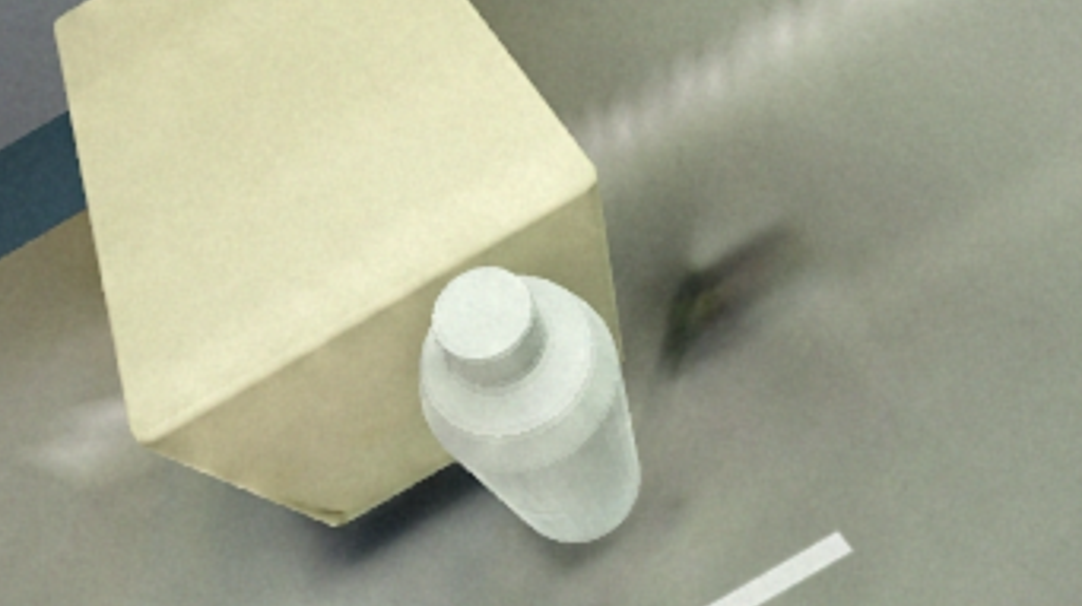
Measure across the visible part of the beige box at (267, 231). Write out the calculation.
Physical size: about 19.8 cm
Endpoints: (111, 324), (526, 79)
Size in the image = sqrt((526 - 111)^2 + (324 - 79)^2) = 482 px
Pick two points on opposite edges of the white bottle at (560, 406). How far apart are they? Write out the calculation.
Physical size: about 6.3 cm
Endpoints: (460, 462), (621, 373)
Size in the image = sqrt((621 - 460)^2 + (462 - 373)^2) = 184 px
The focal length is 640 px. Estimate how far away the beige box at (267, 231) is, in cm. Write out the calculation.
Distance = focal length * physical size / size in the image = 640 * 19.8 / 482 = 26.3 cm
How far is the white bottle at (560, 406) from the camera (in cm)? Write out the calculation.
Distance = focal length * physical size / size in the image = 640 * 6.3 / 184 = 21.9 cm
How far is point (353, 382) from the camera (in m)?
0.266
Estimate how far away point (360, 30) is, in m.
0.298
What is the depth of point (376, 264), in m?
0.242
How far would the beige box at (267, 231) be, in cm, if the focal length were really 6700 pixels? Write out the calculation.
Distance = focal length * physical size / size in the image = 6700 * 19.8 / 482 = 275.2 cm
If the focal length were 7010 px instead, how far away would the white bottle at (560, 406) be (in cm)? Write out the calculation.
Distance = focal length * physical size / size in the image = 7010 * 6.3 / 184 = 240.0 cm
